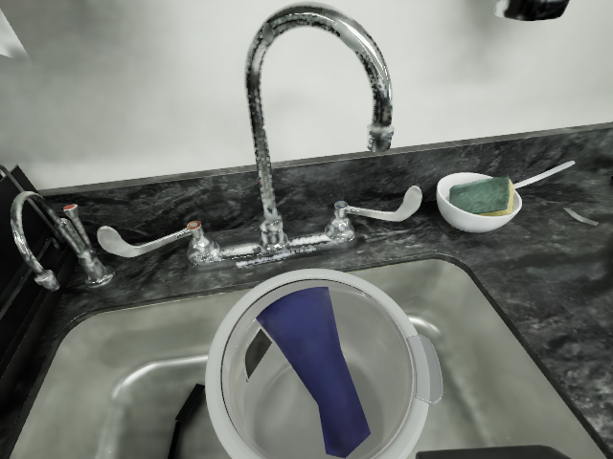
Please determine how far apart the faucet handle at pixel (107,242) and the translucent round lid at pixel (276,379) are. I need it in centimeters. Answer in JSON.
=> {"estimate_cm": 29.8}
depth of the white bowl at pixel (471,223)
I need it in centimeters. Answer in JSON.
=> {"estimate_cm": 43.4}
How far apart, point to point, are the spot at (44,161) and the white bowl at pixel (471,223)? I need it in centimeters. Answer in JSON.
=> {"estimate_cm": 57.3}
Distance from the faucet spout at pixel (349,25) to the black utensil at pixel (199,387)? I need it in centimeters. Answer in JSON.
=> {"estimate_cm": 47.8}
Along the viewing direction, how far away is the faucet spout at pixel (349,25)? I need it in centimeters. Answer in JSON.
=> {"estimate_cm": 22.2}
Is the black utensil at pixel (199,387) further back in the scene than the translucent round lid at pixel (276,379)? Answer in JSON.
=> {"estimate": true}
From this vantage point, how far off is the spot at (420,439)? I need it in centimeters. Answer in JSON.
=> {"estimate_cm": 39.9}
